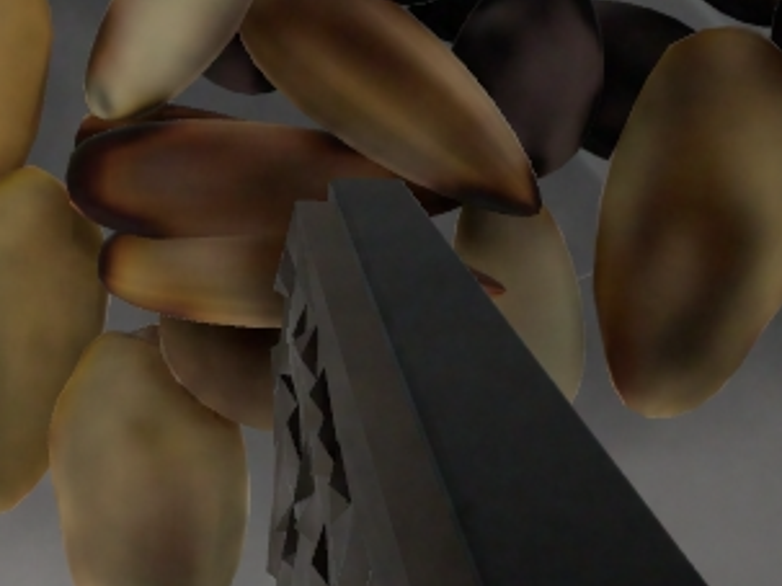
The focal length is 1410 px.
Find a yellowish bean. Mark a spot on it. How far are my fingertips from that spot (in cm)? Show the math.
Where the fingertips would meet: at (112, 398), depth ≈ 8.2 cm
Yellowish bean: at (143, 489), depth ≈ 9.1 cm
Forward = object depth − fingertip depth = 9.1 − 8.2 = 0.9 cm
Right of the fingertips ≈ 0.1 cm
Down from the fingertips ≈ 0.6 cm
Straight-line distance = √(forward² + right² + down²) = √(0.9² + 0.1² + 0.6²) = 1.1 cm
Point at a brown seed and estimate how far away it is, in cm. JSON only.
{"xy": [445, 130], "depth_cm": 8.7}
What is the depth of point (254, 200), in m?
0.089
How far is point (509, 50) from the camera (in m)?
0.091
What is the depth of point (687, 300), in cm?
8.9
